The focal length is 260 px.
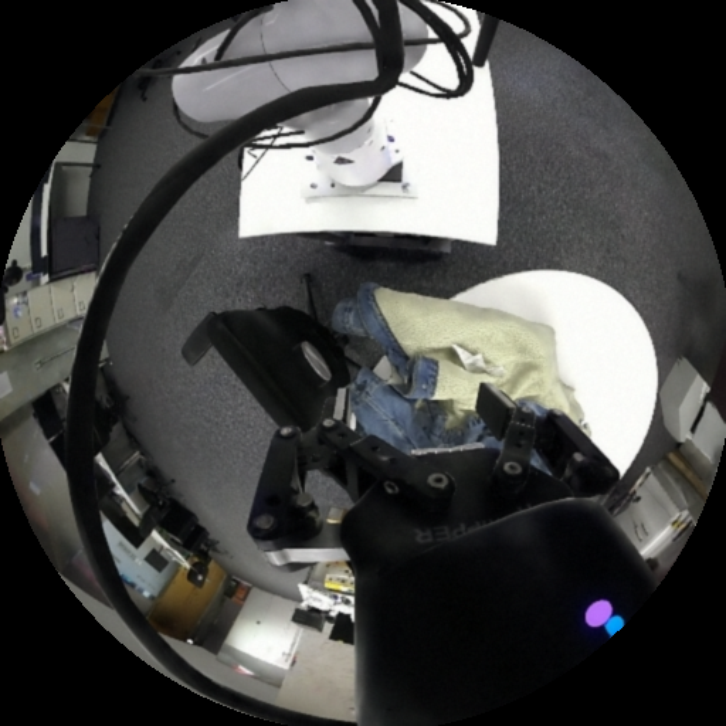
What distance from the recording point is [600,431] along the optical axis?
56.9cm

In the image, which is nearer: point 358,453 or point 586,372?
point 358,453

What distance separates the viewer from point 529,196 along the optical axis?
91.6 centimetres

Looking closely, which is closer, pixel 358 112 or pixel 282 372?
pixel 358 112

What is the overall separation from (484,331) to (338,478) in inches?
17.60

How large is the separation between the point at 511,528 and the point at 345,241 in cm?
124.9

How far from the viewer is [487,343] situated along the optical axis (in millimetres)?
480

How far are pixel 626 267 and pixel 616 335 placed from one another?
111.0cm

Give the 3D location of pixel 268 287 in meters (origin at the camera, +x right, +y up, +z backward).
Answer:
(-0.546, 0.439, -1.365)

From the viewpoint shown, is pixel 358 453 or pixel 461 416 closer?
pixel 358 453

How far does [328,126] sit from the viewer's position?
21.3 centimetres

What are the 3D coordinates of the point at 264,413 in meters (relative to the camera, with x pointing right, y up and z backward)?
(-0.713, -0.364, -1.728)

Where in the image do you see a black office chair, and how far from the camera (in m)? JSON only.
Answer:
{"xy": [274, 362], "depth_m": 0.458}

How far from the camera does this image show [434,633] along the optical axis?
0.071ft

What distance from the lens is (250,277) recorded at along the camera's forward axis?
4.465 ft

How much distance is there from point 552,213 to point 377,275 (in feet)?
3.395

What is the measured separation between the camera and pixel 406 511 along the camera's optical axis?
0.215 feet

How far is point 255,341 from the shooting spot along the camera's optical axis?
1.478 ft
